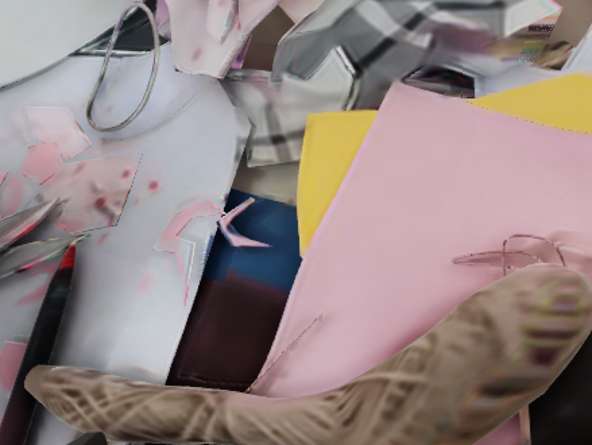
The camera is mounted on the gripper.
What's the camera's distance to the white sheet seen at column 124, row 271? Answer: approximately 0.347 m
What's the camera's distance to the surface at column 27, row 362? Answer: approximately 0.308 m
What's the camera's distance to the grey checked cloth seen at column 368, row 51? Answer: approximately 0.388 m
